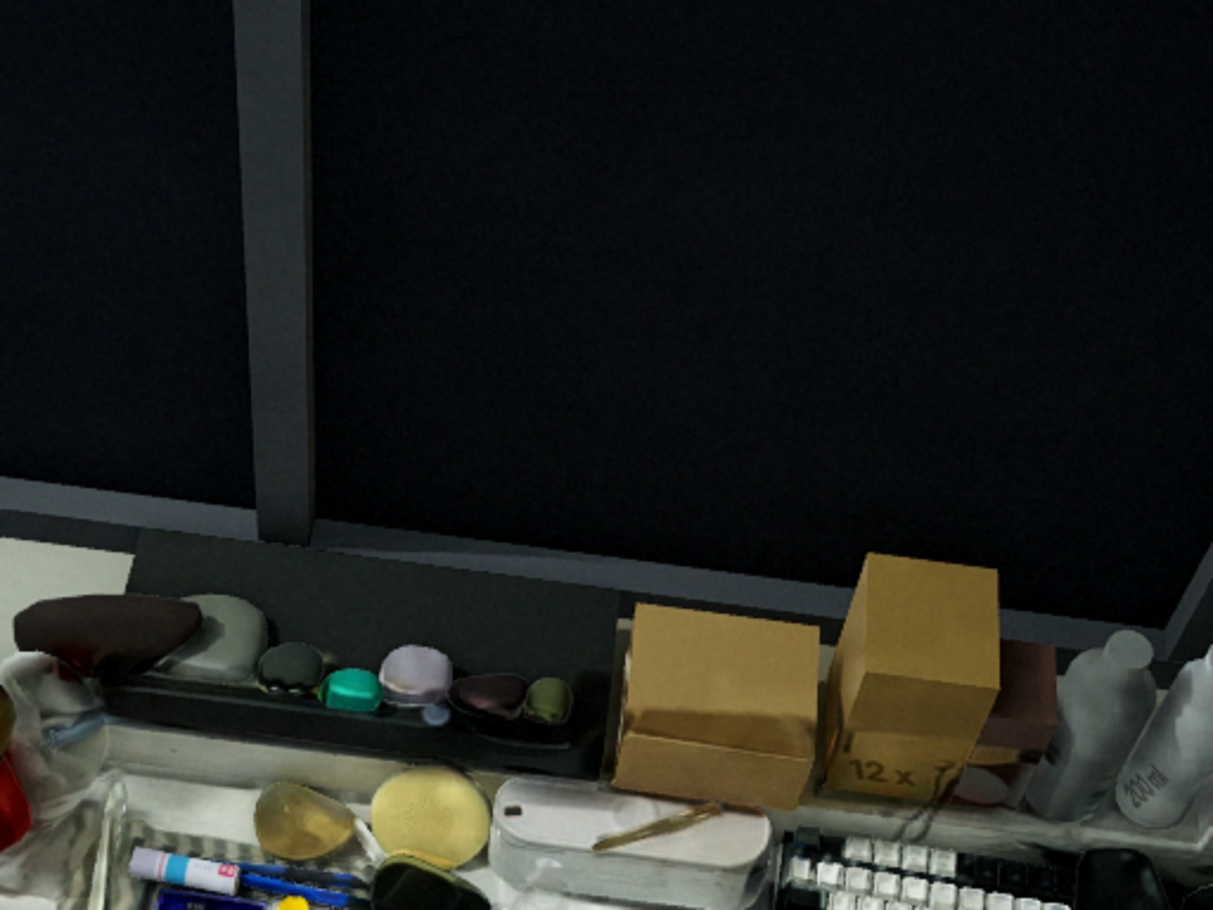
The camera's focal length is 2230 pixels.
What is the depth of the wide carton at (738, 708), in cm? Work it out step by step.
Physical size ≈ 12.6 cm
Edges: (623, 694), (817, 719)
Apparent size = √((817 − 623)² + (719 − 694)²) = 196 px
Depth = focal length × physical size ÷ apparent size = 2230 × 12.6 ÷ 196 = 143.4 cm
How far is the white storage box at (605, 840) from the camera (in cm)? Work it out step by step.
Physical size ≈ 18.1 cm
Edges: (492, 826), (769, 861)
Apparent size = √((769 − 492)² + (861 − 826)²) = 279 px
Depth = focal length × physical size ÷ apparent size = 2230 × 18.1 ÷ 279 = 144.7 cm
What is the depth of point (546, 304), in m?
1.34
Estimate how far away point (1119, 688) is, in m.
1.37
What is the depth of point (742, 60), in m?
1.17
